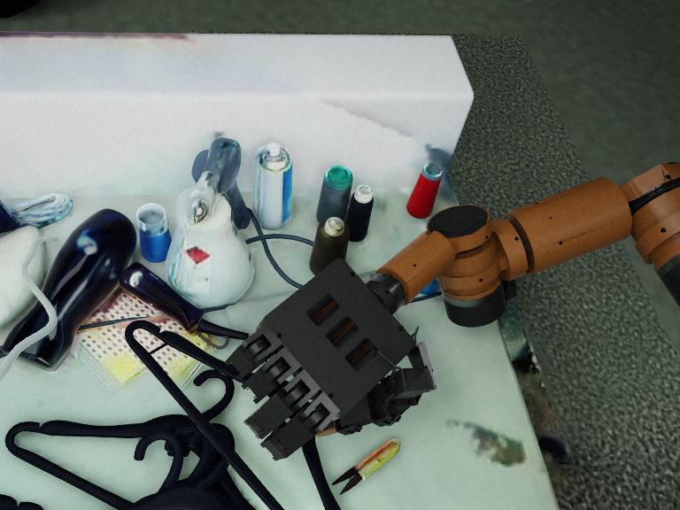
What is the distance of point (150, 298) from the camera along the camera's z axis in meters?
0.846

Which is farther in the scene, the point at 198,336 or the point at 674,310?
the point at 674,310

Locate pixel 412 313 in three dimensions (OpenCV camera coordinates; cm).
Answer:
(10.2, 8.3, 93.0)

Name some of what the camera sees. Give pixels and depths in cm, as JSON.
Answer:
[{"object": "black hanger", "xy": [216, 436], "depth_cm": 68.8}, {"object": "hair dryer", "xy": [90, 253], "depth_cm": 83.6}, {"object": "spray can", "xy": [269, 193], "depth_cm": 92.3}]

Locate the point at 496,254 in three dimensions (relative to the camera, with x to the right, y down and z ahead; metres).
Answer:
(0.192, -0.001, 0.807)

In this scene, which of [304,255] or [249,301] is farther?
[304,255]

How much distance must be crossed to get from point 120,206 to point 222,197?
239 mm

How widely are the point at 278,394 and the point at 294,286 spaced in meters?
0.306

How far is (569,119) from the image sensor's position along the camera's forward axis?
2376 mm

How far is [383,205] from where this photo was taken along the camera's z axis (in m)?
1.041

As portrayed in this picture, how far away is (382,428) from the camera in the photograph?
825 millimetres

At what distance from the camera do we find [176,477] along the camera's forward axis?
725 millimetres

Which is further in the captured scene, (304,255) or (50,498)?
(304,255)

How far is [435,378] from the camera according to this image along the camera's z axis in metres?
0.875

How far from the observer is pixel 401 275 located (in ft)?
2.342

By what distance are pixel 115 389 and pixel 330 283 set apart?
0.322 meters

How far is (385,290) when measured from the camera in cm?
70.2

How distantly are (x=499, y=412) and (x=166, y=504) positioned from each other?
0.429 m
